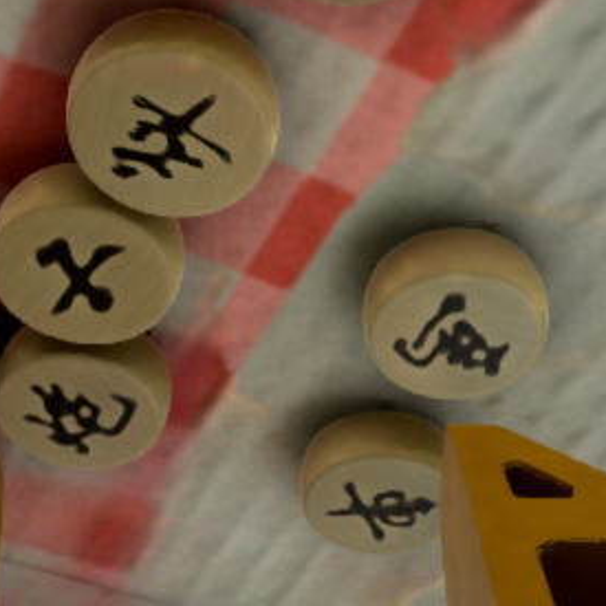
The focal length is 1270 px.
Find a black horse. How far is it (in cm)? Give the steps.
Pixel: (466, 344)
Edges: (363, 312), (548, 312)
Size in pixels = 548 − 363 = 185 px
Real size ≈ 2.6 cm
Distance = focal length × real size ÷ size in pixels = 1270 × 2.6 ÷ 185 = 17.8 cm
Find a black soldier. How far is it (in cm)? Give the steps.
Pixel: (157, 93)
Edges: (66, 113), (279, 113)
Size in pixels = 279 − 66 = 213 px
Real size ≈ 2.6 cm
Distance = focal length × real size ÷ size in pixels = 1270 × 2.6 ÷ 213 = 15.5 cm
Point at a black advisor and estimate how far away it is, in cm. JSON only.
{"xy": [40, 247], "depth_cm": 16.8}
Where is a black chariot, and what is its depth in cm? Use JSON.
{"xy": [364, 490], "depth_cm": 20.1}
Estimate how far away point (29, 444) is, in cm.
19.4
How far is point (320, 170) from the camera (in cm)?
17.2
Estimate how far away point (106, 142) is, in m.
0.157
